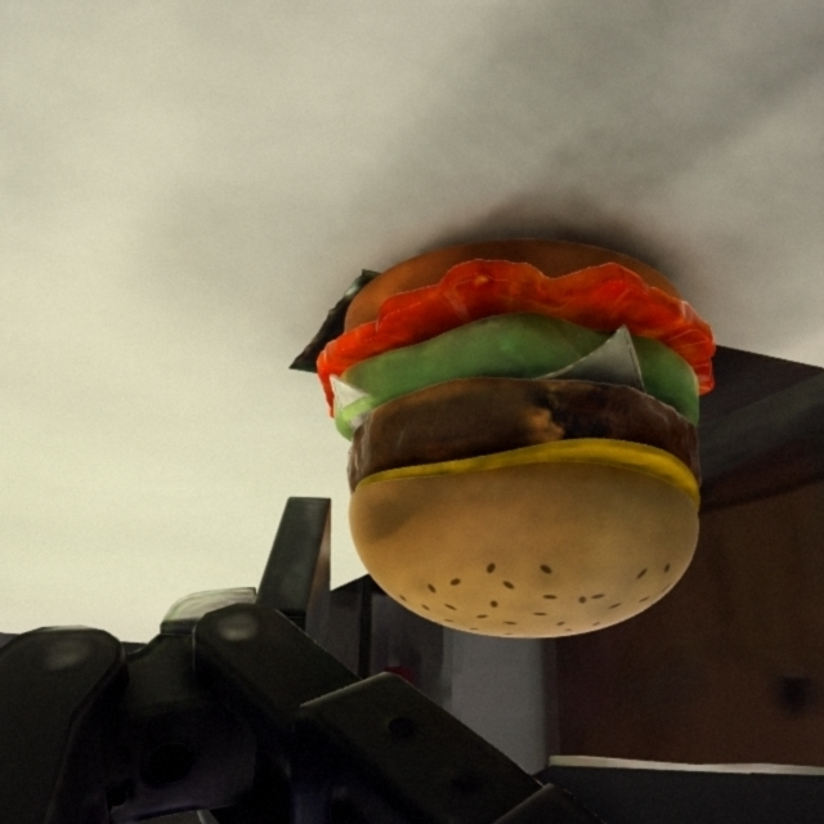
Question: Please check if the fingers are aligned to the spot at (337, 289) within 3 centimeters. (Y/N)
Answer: N

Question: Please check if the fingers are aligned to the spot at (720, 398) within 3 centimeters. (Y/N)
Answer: N

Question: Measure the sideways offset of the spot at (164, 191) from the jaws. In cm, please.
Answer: left: 7.0 centimeters

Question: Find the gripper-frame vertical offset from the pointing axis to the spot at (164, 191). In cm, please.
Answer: up: 5.8 centimeters

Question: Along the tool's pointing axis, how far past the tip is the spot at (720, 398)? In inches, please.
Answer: 2.9 inches

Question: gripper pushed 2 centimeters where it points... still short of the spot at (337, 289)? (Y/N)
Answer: Y

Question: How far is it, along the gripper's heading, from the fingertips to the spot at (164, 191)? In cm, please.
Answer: 0.7 centimeters

